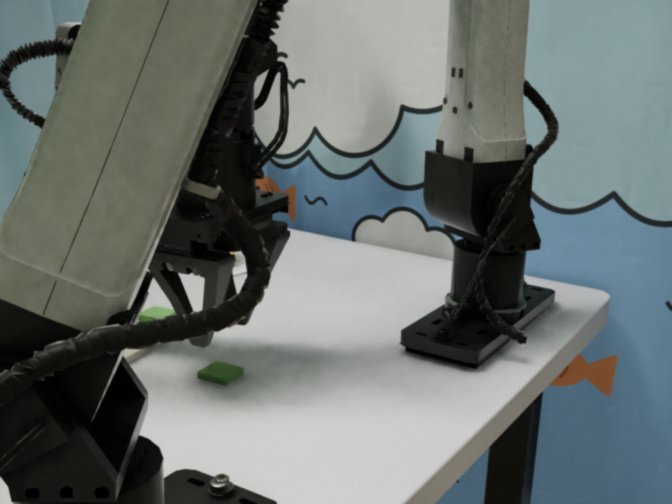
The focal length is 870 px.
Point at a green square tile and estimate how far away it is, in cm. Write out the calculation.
Position in the image: (226, 377)
Edge pixels: (202, 368), (238, 377)
Apparent size = √((238 − 202)² + (377 − 368)²) = 37 px
Physical size ≈ 2.7 cm
Distance = focal length × physical size ÷ apparent size = 870 × 2.7 ÷ 37 = 63.5 cm
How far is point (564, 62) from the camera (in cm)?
86.1
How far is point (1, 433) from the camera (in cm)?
31.3
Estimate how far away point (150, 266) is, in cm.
59.9
